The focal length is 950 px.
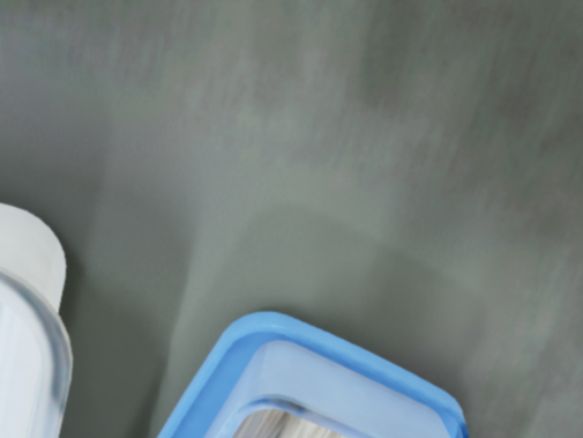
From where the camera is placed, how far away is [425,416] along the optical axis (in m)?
0.26

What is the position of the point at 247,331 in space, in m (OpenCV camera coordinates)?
(-0.012, 0.030, 0.256)

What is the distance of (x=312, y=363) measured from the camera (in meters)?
0.26

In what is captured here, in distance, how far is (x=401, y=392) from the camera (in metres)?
0.27

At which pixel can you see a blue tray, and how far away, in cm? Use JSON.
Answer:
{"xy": [354, 396], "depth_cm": 25.2}

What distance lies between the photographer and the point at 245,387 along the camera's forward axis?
0.809 ft

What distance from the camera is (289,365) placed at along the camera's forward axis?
0.819 feet

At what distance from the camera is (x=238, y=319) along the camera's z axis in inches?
10.37

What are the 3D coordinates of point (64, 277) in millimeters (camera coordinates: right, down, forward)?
(-60, 15, 252)

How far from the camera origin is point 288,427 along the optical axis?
26.6 cm

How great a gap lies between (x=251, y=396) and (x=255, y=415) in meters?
0.03

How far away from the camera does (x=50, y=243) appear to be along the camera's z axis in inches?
9.70
